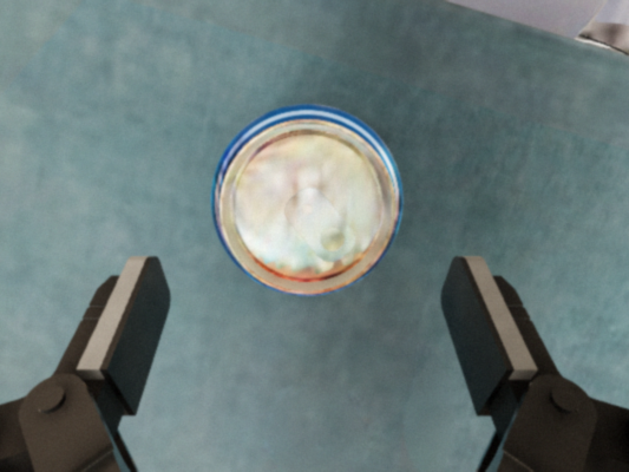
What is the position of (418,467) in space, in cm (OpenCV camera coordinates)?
(7.1, 15.8, 27.2)

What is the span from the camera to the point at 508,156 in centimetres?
23.1

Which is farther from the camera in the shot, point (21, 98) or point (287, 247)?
point (21, 98)

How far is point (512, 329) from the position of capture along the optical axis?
93 millimetres

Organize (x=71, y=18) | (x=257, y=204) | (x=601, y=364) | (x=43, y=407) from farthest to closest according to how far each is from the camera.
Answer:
(x=601, y=364)
(x=71, y=18)
(x=257, y=204)
(x=43, y=407)

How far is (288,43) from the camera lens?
0.706ft

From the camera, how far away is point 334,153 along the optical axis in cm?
12.1

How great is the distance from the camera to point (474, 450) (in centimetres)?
27.0

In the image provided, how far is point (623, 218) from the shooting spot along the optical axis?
0.789 feet

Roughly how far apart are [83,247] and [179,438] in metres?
0.141

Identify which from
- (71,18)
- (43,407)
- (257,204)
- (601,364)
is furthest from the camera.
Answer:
(601,364)

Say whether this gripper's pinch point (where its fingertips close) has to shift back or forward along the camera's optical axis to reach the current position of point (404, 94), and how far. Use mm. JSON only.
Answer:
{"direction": "forward", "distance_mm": 99}

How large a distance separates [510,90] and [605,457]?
19.9cm

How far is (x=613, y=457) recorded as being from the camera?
3.02 inches

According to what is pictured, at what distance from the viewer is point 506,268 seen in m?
0.245

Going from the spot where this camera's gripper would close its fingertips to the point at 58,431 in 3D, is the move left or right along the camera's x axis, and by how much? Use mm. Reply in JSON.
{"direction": "left", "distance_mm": 45}

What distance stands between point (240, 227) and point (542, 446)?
93mm

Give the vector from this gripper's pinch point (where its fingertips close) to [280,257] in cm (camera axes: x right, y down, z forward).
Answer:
(-0.8, -0.1, 0.3)

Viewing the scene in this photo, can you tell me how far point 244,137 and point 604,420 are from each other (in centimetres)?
11.4

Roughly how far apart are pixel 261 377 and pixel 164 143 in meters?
0.156

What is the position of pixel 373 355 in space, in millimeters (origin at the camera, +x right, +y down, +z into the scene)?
(38, 77, 254)

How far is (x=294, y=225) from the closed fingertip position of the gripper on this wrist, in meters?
0.012

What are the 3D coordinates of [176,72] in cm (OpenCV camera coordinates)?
(-7.6, -9.0, 21.6)

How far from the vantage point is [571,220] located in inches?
9.44

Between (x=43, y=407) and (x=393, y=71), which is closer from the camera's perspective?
(x=43, y=407)

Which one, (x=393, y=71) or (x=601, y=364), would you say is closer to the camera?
(x=393, y=71)

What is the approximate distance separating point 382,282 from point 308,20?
155 millimetres
